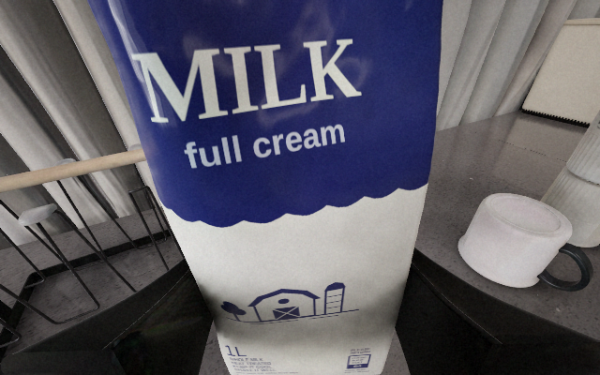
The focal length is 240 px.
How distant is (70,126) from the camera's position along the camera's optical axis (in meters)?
0.335

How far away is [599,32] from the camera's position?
617 mm

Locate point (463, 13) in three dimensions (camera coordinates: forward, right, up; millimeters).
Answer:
(504, 341, 363)

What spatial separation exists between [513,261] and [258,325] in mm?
336

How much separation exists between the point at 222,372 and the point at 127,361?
24.3 centimetres

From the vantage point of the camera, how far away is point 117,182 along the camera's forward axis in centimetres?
40.9

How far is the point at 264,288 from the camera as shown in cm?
6.5

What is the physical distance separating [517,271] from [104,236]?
597mm

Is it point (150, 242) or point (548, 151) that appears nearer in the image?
point (150, 242)

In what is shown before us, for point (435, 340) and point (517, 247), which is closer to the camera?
point (435, 340)

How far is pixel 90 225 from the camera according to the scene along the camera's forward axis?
0.427 m

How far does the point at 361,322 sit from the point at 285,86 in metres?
0.085

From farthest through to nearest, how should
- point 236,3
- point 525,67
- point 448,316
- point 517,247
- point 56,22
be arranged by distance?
1. point 525,67
2. point 56,22
3. point 517,247
4. point 448,316
5. point 236,3

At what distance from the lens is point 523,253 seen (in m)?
0.275

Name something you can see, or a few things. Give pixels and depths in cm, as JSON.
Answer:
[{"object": "white mug", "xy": [525, 227], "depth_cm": 27.4}, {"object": "cup rack", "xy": [82, 167], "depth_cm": 23.7}]

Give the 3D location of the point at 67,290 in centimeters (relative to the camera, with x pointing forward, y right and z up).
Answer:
(32.2, -30.9, -13.7)

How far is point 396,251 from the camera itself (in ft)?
0.224

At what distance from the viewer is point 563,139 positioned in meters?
0.637
